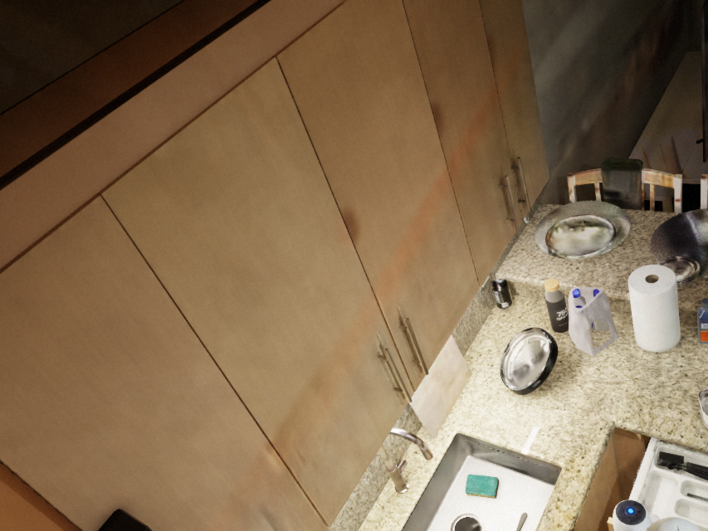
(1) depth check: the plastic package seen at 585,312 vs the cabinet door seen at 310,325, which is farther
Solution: the plastic package
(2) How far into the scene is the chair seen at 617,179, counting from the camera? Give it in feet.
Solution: roughly 8.8 feet
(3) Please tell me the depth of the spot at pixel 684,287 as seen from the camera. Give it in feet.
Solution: roughly 7.2 feet
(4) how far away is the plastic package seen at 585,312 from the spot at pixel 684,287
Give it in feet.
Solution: roughly 1.2 feet
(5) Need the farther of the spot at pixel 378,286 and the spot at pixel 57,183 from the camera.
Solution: the spot at pixel 378,286
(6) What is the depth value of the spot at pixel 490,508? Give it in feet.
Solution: roughly 6.9 feet
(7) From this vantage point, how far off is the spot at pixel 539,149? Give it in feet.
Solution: roughly 6.8 feet
